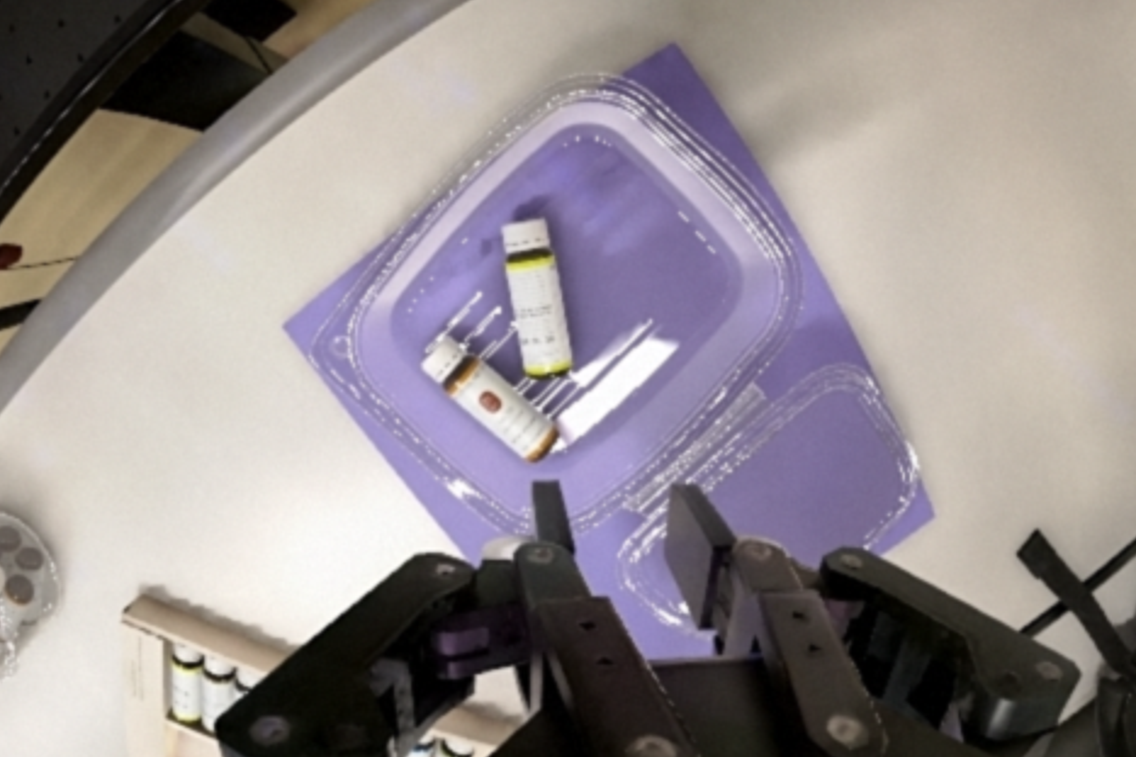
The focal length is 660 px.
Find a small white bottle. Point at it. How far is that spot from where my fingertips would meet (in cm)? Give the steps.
Where the fingertips would meet: at (612, 516), depth: about 17.2 cm
Small white bottle: at (531, 305), depth: about 31.1 cm
Forward = object depth - fingertip depth = 31.1 - 17.2 = 13.9 cm
Right of the fingertips: about -2.2 cm
Down from the fingertips: about -8.4 cm
Straight-line distance = sqrt(forward^2 + right^2 + down^2) = sqrt(13.9^2 + (-2.2)^2 + (-8.4)^2) = 16.4 cm
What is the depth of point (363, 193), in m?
0.320
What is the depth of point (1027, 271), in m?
0.325
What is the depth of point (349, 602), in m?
0.401
